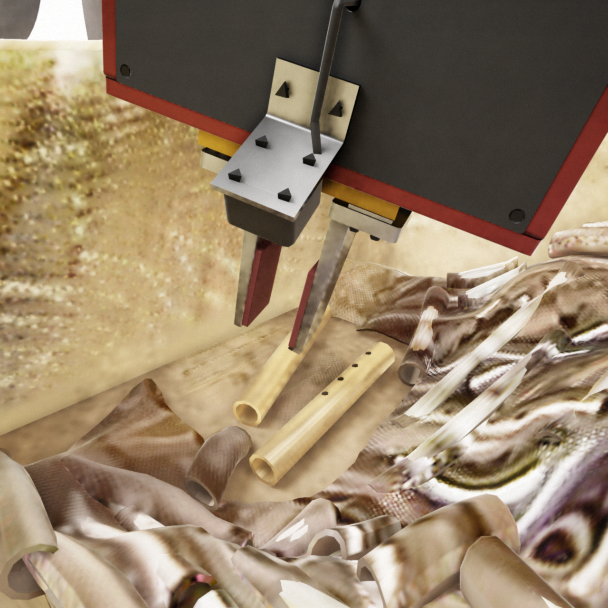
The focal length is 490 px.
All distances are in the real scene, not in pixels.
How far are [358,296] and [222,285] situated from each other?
95mm

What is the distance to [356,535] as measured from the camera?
0.138 metres

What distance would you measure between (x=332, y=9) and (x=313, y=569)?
142 mm

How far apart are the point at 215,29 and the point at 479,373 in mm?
177

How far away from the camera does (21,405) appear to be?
0.220 m

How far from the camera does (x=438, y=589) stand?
4.45 inches

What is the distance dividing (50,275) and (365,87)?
15.5cm

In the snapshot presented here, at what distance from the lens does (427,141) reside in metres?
0.143

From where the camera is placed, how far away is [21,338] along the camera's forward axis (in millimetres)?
211

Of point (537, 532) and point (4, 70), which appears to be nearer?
point (537, 532)

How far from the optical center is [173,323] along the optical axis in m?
0.264

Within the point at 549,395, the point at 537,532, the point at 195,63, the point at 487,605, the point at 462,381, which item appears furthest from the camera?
the point at 462,381

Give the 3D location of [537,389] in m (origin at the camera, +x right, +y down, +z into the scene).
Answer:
(0.094, 0.034, 0.195)

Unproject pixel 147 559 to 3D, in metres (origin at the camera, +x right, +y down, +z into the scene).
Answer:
(-0.038, 0.062, 0.119)

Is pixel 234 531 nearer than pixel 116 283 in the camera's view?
Yes

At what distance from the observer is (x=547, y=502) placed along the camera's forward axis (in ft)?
0.475

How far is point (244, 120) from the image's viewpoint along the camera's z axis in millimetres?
162

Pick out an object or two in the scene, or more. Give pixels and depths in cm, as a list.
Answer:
- pale yellow tube (359, 376): 24.3 cm
